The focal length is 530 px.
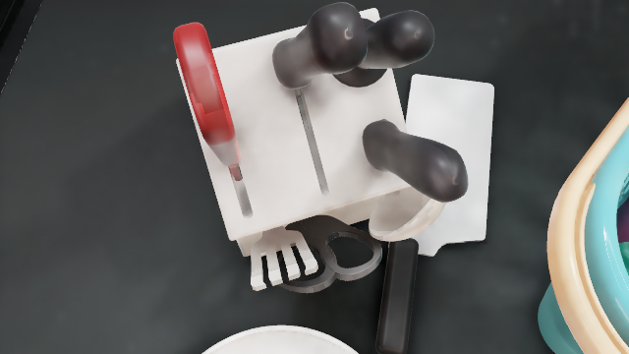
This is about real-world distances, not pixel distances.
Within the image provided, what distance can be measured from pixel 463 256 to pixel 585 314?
141 millimetres

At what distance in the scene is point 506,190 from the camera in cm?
29.8

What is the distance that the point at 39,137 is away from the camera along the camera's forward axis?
0.311 m

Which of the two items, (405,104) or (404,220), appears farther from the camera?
(405,104)

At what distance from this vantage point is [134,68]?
33.1 cm

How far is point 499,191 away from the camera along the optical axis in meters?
0.298

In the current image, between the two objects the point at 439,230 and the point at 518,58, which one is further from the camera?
the point at 518,58

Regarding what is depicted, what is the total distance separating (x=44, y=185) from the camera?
29.9 centimetres

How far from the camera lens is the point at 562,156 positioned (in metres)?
0.307

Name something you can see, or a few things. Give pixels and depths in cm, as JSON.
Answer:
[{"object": "red handled utensil", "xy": [197, 55], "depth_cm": 9.1}, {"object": "dark handled knife", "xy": [306, 54], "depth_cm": 13.9}, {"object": "toy fork", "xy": [286, 238], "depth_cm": 20.7}, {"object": "dark grey scissors", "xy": [317, 234], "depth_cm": 22.7}]

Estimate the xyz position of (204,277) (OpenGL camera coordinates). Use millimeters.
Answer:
(-57, -53, -278)

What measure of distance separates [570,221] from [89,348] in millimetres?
227

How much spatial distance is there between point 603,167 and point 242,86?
0.379 feet

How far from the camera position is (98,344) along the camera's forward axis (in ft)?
0.867

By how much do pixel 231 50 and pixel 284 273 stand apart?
142 millimetres

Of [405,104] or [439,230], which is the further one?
[405,104]

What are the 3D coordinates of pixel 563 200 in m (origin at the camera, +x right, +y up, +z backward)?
(0.074, -0.007, -0.159)

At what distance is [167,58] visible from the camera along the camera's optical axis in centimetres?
33.4
